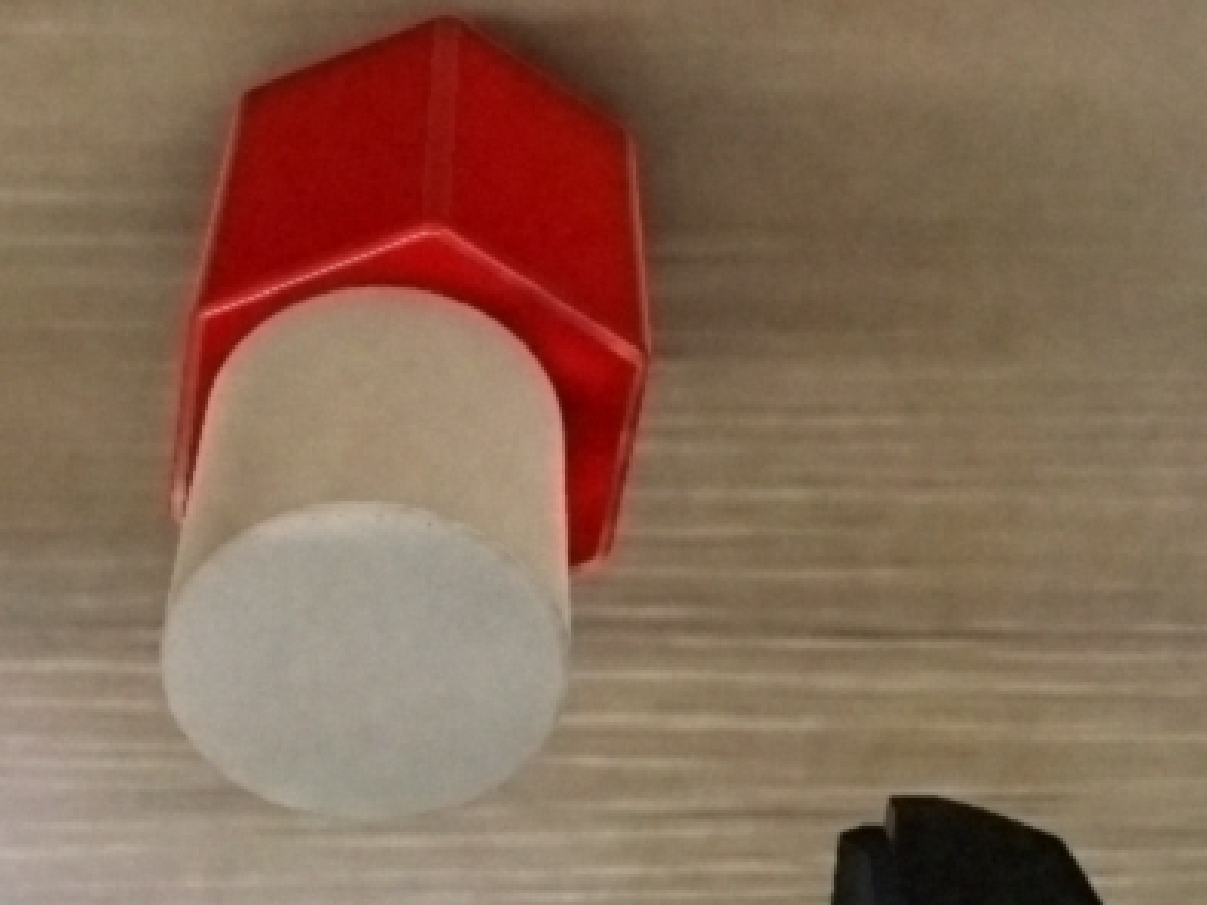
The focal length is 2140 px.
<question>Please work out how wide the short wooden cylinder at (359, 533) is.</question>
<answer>Something like 0.028m.</answer>
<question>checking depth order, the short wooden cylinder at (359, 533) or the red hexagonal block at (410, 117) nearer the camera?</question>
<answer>The short wooden cylinder is closer.</answer>
